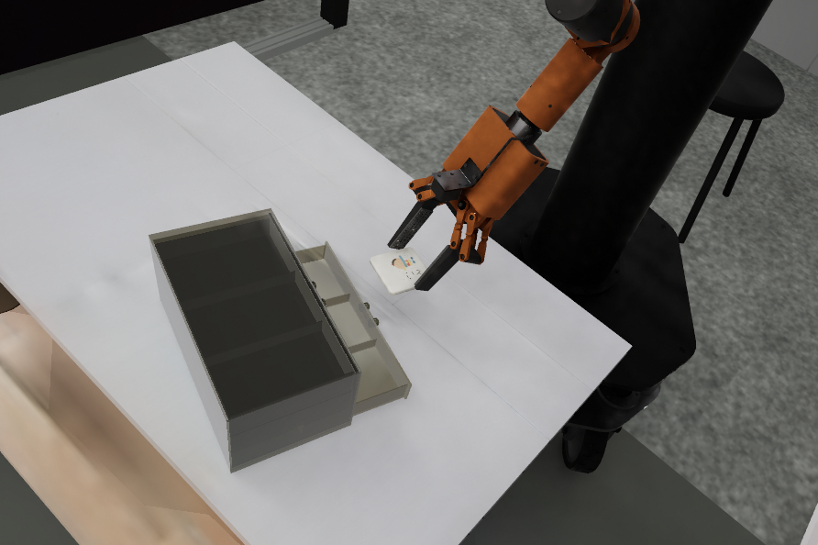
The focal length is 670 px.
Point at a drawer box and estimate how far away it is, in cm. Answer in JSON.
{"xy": [259, 339], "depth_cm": 62.9}
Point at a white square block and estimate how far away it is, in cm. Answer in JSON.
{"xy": [390, 272], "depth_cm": 75.4}
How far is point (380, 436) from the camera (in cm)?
70.7
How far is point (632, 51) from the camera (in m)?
0.881
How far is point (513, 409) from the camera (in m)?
0.767
